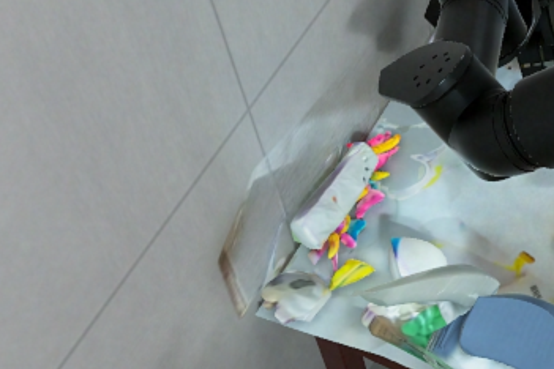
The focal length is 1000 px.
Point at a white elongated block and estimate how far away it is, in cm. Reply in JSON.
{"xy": [362, 163], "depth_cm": 129.5}
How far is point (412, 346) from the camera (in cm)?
112.4
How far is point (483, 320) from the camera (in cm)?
105.7
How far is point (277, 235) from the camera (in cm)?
125.1
